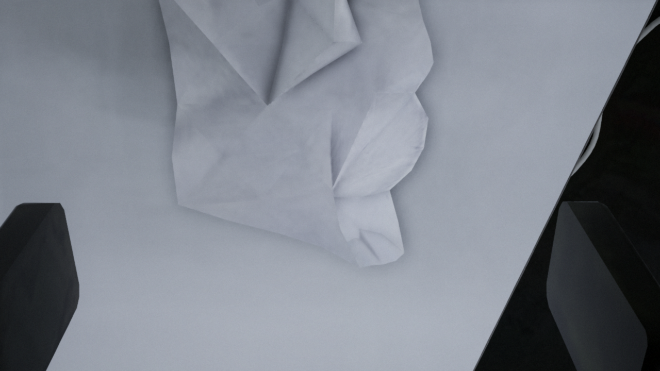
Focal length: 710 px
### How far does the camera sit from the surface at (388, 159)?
0.185 m

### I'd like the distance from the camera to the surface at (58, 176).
0.213 m

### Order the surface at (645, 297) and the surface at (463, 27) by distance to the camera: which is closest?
The surface at (645, 297)

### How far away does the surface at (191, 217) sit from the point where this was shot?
0.220 m

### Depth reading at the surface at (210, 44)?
0.157 m

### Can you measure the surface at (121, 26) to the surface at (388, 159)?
0.080 m

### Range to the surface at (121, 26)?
0.191 m

